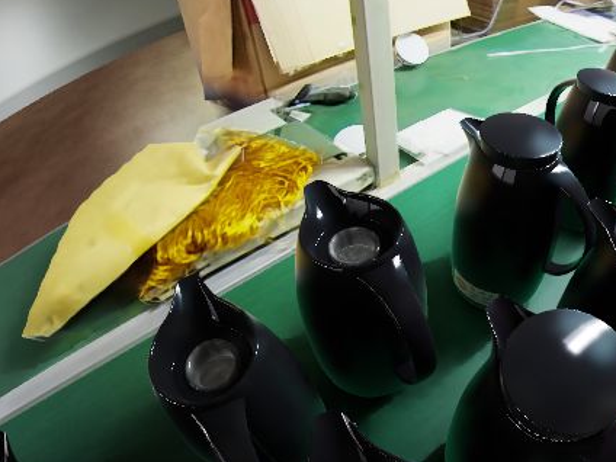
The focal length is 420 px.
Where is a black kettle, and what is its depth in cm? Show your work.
Location: (362, 346)
Endpoints: (296, 296), (423, 276)
Size in pixels = sqrt((423 - 296)^2 + (296 - 276)^2) = 129 px
Actual size ≈ 10.3 cm
Distance = focal length * actual size / size in pixels = 420 * 10.3 / 129 = 33.5 cm
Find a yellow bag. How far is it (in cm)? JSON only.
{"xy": [150, 211], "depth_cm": 51.2}
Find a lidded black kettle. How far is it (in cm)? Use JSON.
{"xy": [484, 246], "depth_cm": 40.4}
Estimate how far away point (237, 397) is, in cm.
22.8
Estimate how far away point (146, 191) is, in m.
0.54
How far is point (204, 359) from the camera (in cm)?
27.6
